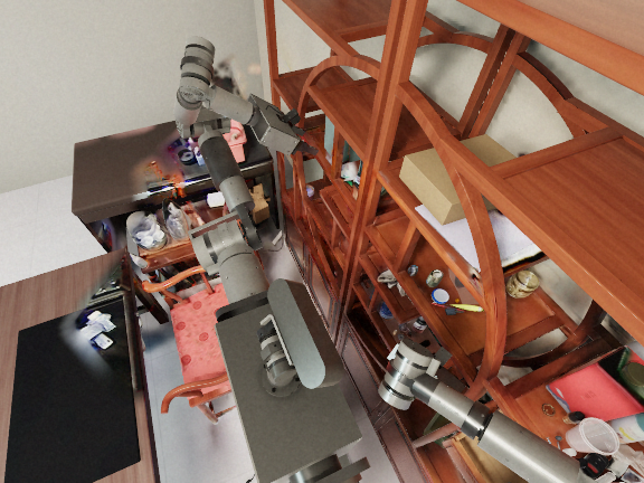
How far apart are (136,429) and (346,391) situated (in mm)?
1209

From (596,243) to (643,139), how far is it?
31.3cm

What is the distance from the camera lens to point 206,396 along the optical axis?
60.15 inches

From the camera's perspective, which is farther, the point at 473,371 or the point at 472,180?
the point at 473,371

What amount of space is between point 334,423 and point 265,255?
213.8 cm

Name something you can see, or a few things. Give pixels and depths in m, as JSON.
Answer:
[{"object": "clear plastic cup", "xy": [607, 438], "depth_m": 0.693}, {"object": "tall red box", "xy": [623, 388], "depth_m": 0.642}, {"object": "crumpled clear wrapper", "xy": [622, 463], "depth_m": 0.710}]

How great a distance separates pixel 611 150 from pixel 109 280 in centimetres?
183.7

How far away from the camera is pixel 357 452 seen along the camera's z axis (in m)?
1.859

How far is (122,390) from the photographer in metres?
1.247

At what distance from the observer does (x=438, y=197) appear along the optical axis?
0.792m

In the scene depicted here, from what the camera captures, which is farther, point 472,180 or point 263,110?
point 263,110

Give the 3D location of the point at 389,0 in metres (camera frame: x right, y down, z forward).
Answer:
(0.213, -0.785, 1.117)

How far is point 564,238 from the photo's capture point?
1.749 ft

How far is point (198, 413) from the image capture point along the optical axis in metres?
1.920

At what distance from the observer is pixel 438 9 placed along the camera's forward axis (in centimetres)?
107.3

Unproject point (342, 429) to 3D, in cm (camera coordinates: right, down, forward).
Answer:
(2.9, 29.4, 52.8)

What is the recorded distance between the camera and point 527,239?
80.1cm

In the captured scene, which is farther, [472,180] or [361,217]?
[361,217]
